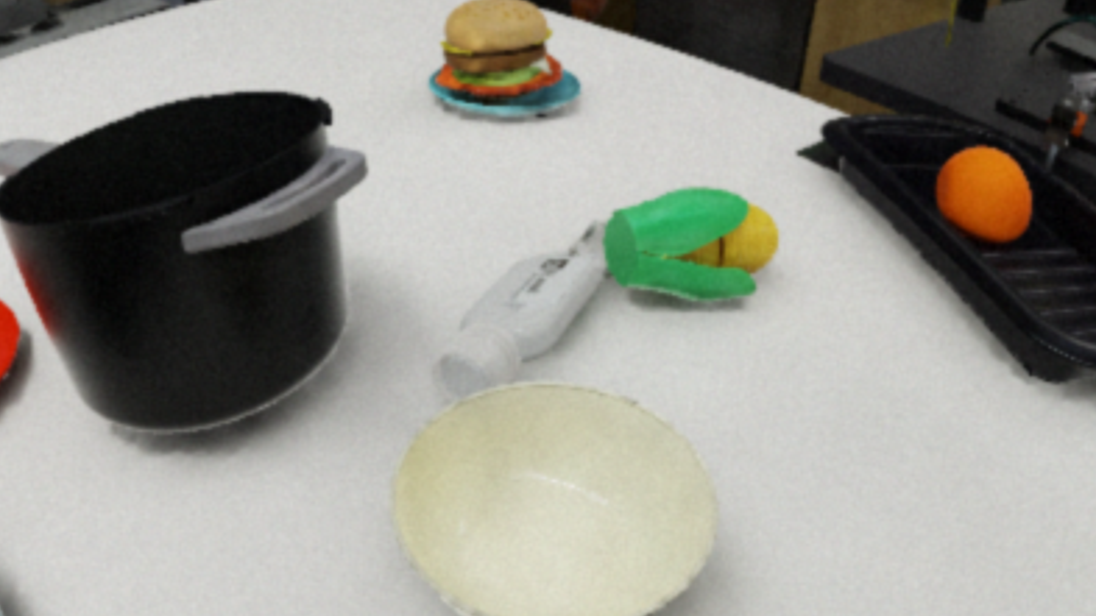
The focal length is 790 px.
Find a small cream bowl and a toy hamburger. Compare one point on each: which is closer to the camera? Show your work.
Small cream bowl: pixel (500, 458), depth ≈ 22.8 cm
Toy hamburger: pixel (481, 57), depth ≈ 46.1 cm
Comparison: 22.8 < 46.1
Closer: small cream bowl
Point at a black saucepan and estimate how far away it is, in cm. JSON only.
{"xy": [204, 241], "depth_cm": 19.6}
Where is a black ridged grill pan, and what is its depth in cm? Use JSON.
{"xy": [1072, 291], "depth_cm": 34.5}
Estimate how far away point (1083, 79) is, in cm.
50.7
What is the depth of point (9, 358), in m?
0.255
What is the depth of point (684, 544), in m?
0.198
